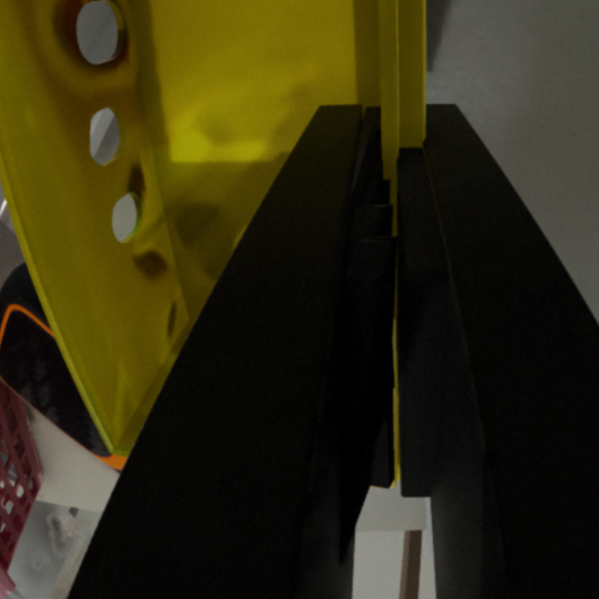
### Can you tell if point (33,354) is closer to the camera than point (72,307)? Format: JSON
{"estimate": false}

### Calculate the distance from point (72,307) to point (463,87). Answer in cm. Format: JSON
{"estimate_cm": 11.3}

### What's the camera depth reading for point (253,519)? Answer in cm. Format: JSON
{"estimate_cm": 1.9}

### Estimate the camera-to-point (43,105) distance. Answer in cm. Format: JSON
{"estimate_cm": 7.1}

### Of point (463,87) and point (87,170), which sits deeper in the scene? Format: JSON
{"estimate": "point (463,87)"}

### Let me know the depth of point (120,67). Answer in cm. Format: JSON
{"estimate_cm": 8.8}

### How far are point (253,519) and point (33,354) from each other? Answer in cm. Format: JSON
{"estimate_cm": 19.7}

